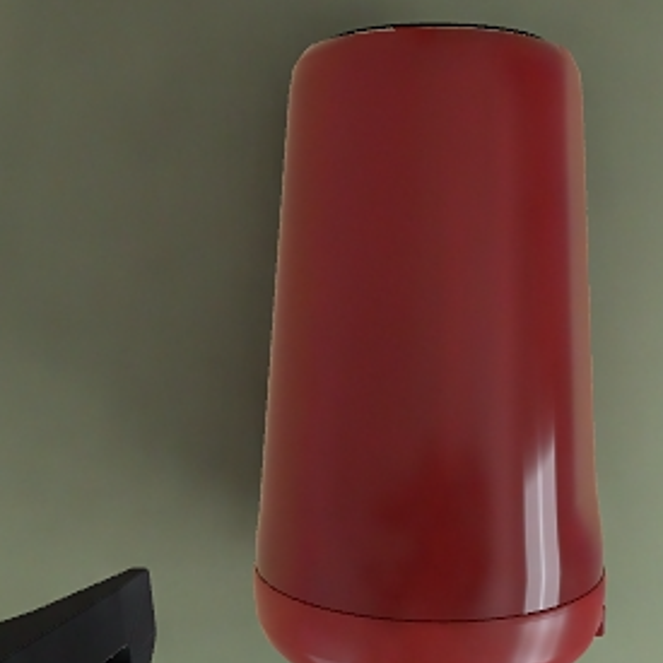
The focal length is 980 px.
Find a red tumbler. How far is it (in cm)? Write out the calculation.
Position in the image: (456, 345)
Edge pixels: (429, 21), (429, 619)
Span in the image = 619 − 21 = 598 px
Physical span ≈ 12.1 cm
Depth = focal length × physical span ÷ span in the image = 980 × 12.1 ÷ 598 = 19.8 cm
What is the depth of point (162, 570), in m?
0.281
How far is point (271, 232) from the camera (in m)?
0.262
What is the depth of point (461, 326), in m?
0.199
